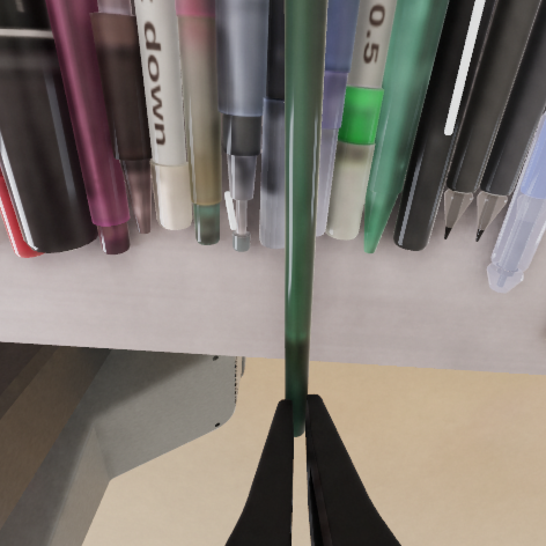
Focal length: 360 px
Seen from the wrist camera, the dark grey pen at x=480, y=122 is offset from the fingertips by 4.4cm to the right.
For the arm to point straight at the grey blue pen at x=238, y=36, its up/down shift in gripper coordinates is 8.5cm up.
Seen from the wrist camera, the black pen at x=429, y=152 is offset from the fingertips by 3.3cm to the right.
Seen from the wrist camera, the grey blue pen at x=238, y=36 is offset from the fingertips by 1.4cm to the left.
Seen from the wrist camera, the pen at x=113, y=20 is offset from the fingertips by 4.1cm to the left.
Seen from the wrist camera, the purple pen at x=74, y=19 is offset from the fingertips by 5.0cm to the left.
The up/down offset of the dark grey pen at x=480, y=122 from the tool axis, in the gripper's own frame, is 6.7cm up.
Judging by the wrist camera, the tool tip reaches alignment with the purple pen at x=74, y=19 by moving up.
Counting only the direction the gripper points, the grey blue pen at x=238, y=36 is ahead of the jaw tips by 3.1cm.
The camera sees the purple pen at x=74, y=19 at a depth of 8.0cm.
